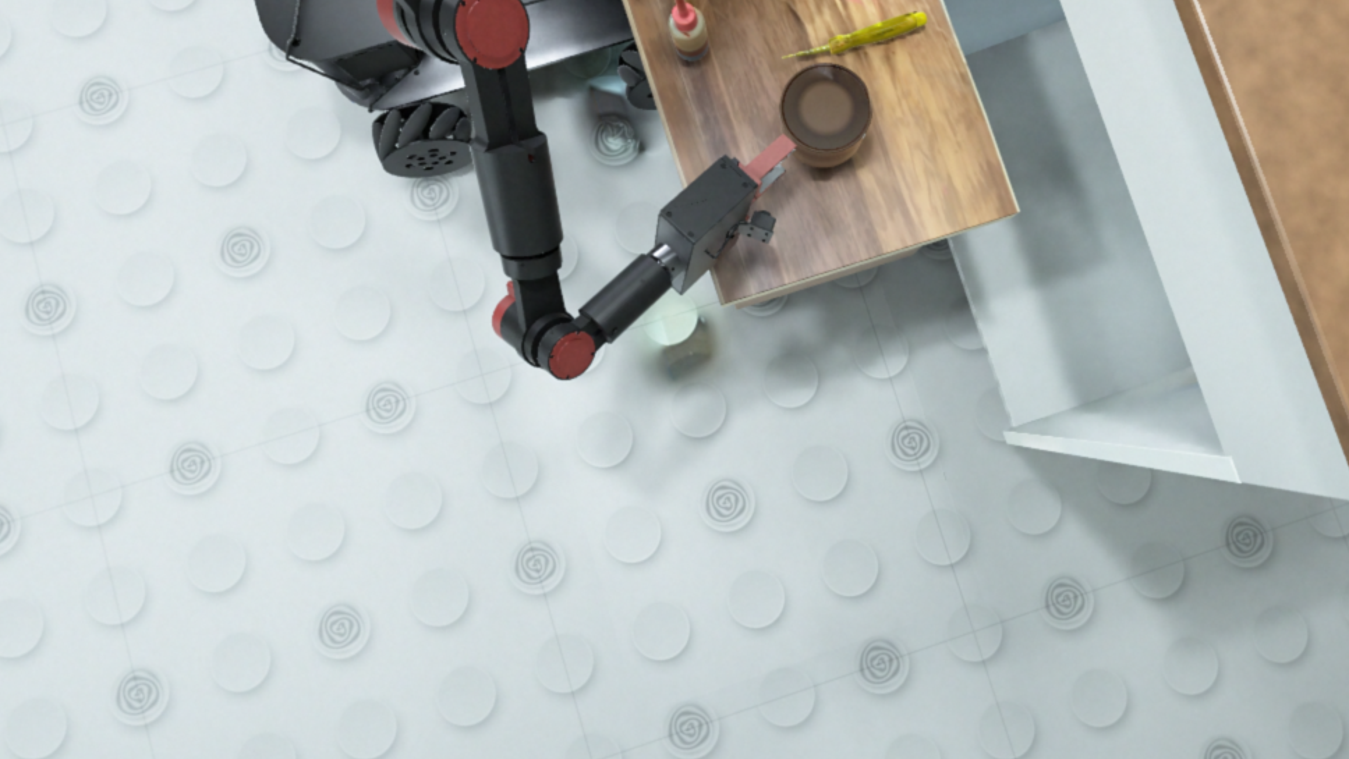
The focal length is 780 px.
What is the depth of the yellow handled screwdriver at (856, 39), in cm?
88.3
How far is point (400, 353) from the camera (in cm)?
130.5
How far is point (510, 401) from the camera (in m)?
1.303
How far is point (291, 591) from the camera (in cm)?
126.3
